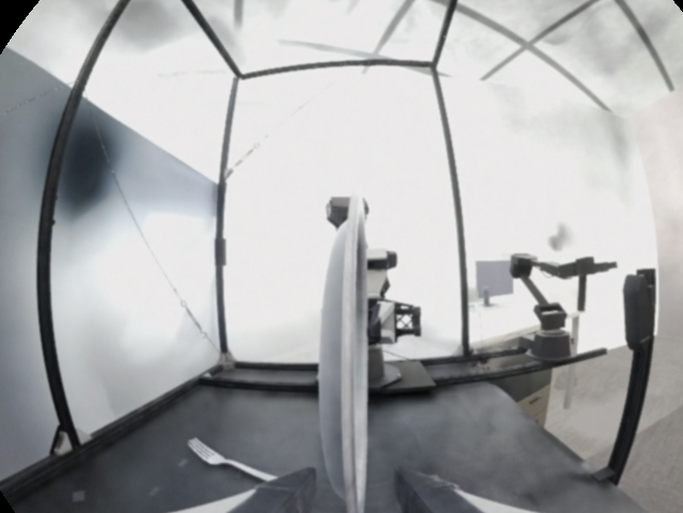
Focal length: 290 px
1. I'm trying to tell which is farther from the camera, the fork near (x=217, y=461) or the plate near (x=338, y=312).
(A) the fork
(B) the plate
A
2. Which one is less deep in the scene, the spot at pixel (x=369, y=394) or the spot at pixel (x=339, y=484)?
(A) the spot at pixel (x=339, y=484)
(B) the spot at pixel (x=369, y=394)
A
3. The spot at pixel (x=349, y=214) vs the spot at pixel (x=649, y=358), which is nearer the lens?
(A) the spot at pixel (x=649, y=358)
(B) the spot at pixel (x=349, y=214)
B
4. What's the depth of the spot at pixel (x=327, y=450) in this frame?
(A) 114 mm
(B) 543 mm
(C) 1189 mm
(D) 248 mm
A
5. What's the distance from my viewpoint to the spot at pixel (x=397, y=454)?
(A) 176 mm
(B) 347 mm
B
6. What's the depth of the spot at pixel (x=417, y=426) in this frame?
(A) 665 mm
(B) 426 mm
B
